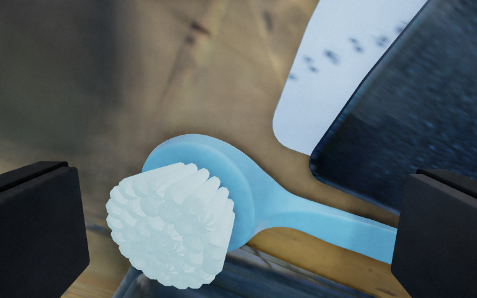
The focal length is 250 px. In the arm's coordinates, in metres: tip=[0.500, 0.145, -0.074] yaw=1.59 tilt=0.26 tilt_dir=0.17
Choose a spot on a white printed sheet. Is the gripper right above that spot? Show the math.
White printed sheet: at (330, 44)
Where the gripper would land: (239, 200)
Offset right in the picture ≈ 0.024 m
Offset up in the picture ≈ 0.039 m
Picture right, in the arm's axes = (cos(yaw), sin(yaw)) = (cos(1.59), sin(1.59)) = (-0.019, 1.000)
Picture up, in the arm's axes = (-sin(yaw), cos(yaw)) = (-1.000, -0.019)
Move = offset right × picture right + offset up × picture up = 0.024 × (-0.019, 1.000) + 0.039 × (-1.000, -0.019) = (-0.039, 0.023) m
Target = tip + move = (0.500, 0.145) + (-0.039, 0.023) = (0.461, 0.168) m
Distance to move = √((-0.039)² + 0.023²) = 0.045 m
Lined up (within 0.02 m)? 0.045 ≥ 0.02, so no
